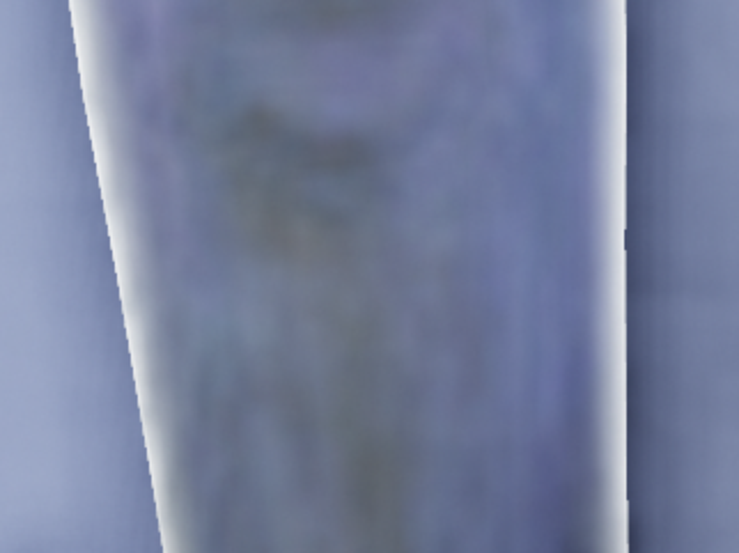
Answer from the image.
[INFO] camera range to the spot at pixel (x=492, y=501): 83 mm
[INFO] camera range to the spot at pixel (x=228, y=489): 84 mm
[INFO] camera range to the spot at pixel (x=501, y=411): 81 mm
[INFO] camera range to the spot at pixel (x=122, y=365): 114 mm
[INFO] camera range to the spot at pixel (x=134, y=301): 85 mm
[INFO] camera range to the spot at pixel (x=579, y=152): 79 mm
